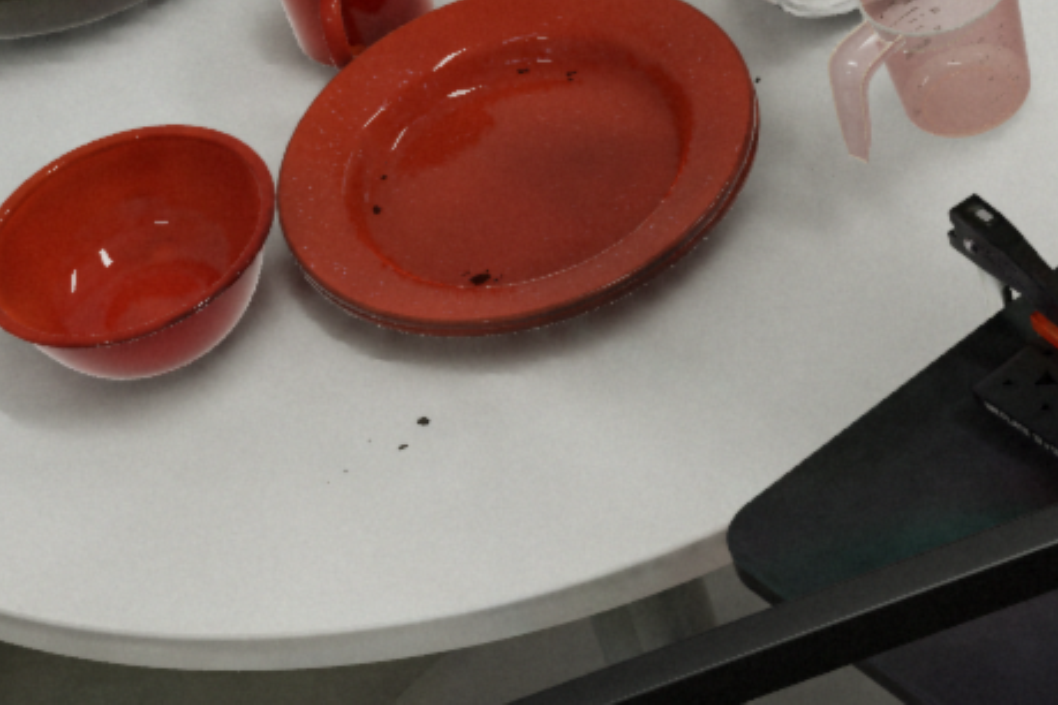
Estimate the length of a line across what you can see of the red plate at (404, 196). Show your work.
Actual size ~ 25.9 cm
Opposite edges: (281, 232), (750, 75)
Size in the image = sqrt((750 - 281)**2 + (232 - 75)**2) = 495 px
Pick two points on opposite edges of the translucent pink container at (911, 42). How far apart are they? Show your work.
Actual size ~ 10.4 cm
Opposite edges: (830, 58), (1023, 22)
Size in the image = sqrt((1023 - 830)**2 + (58 - 22)**2) = 196 px
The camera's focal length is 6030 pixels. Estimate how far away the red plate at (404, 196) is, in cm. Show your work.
Depth = focal length * actual size / size in the image = 6030 * 25.9 / 495 = 315.5 cm
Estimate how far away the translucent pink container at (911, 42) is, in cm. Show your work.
Depth = focal length * actual size / size in the image = 6030 * 10.4 / 196 = 320.0 cm
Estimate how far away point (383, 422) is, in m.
3.088
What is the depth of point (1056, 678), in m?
2.658
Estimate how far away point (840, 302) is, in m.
3.057
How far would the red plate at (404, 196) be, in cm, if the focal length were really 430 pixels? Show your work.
Depth = focal length * actual size / size in the image = 430 * 25.9 / 495 = 22.5 cm
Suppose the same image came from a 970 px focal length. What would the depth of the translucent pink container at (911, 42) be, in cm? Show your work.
Depth = focal length * actual size / size in the image = 970 * 10.4 / 196 = 51.5 cm
